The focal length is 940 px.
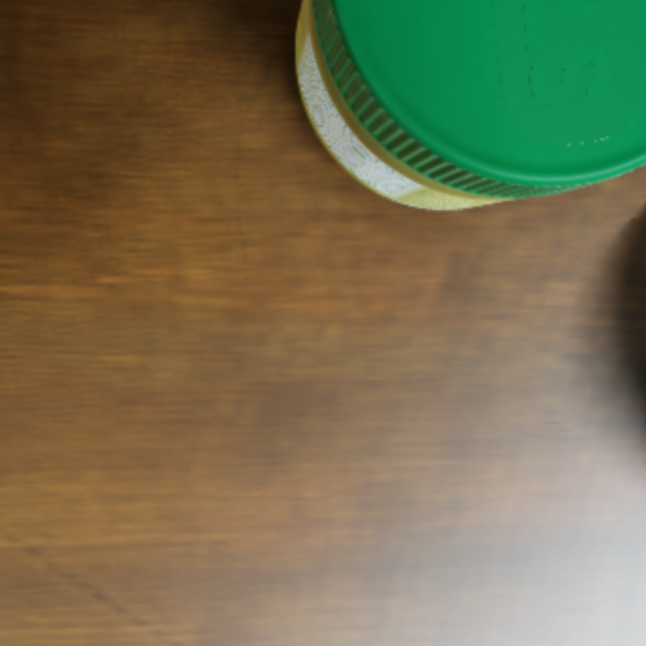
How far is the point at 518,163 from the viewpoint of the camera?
13.8 centimetres

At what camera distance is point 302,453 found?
0.732 ft

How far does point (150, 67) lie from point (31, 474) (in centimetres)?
9.7

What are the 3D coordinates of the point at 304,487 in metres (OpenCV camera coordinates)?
(-0.005, 0.040, 0.224)

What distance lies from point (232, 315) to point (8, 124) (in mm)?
65

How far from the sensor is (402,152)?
0.151 meters

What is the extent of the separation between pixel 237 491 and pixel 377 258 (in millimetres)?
65

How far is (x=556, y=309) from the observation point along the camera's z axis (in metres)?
0.225

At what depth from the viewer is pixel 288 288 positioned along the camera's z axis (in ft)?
0.722

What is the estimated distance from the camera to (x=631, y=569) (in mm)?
232

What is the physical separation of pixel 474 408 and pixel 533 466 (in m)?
0.021

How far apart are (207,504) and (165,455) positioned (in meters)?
0.016

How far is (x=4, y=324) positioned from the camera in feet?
0.707

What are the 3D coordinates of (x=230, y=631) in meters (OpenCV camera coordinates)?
(-0.023, 0.076, 0.225)

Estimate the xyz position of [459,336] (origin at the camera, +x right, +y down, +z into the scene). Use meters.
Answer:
(0.032, 0.003, 0.224)

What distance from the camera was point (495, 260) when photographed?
22.3 centimetres

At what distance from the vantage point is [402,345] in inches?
8.79
